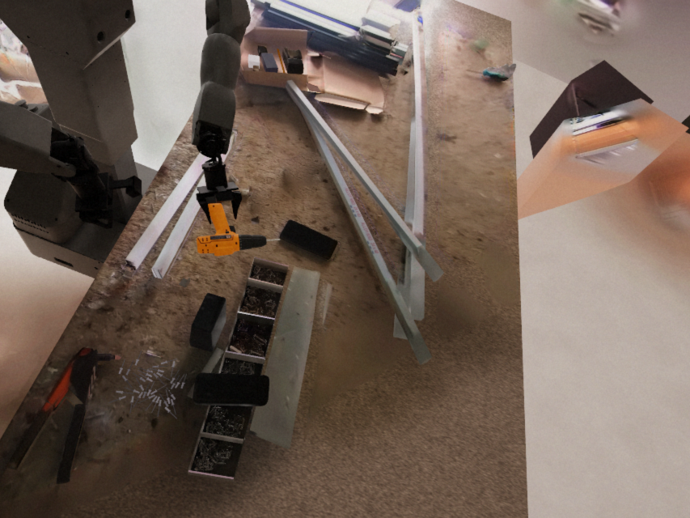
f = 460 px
What's the distance from my viewpoint to the long grey-green slab near (302, 280)? (Unit: meters)
Answer: 1.31 meters
What's the distance from my viewpoint to the long grey aluminium profile near (430, 262)? (Unit: meters)
Answer: 1.38 meters
What's the distance from my viewpoint to the yellow cordless drill near (225, 239)? (Unit: meters)
Answer: 1.32 meters
What's the distance from my viewpoint to the spot at (37, 210)? (Unit: meters)
Answer: 1.75 meters
What's the distance from my viewpoint to the spot at (135, 199)? (Unit: meters)
Answer: 1.90 meters
What's the distance from my viewpoint to the black case near (230, 394)? (Unit: meters)
Answer: 1.09 meters
